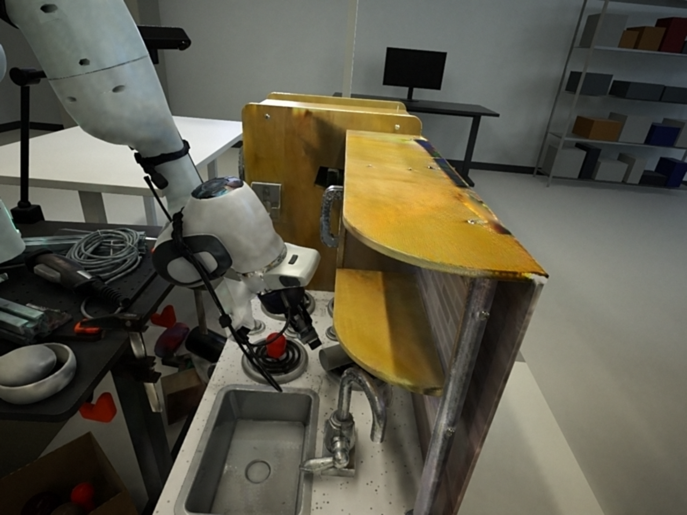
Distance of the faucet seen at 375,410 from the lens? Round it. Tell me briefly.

Approximately 51 centimeters.

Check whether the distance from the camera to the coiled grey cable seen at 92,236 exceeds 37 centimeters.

yes

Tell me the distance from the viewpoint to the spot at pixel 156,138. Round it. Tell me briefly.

52 centimeters, roughly.

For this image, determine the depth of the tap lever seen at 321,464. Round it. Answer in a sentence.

The camera is 58 centimeters from the tap lever seen at 321,464.

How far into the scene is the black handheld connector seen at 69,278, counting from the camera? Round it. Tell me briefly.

About 70 centimeters.

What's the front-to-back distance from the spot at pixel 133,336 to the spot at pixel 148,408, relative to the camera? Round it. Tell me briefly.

26 centimeters.

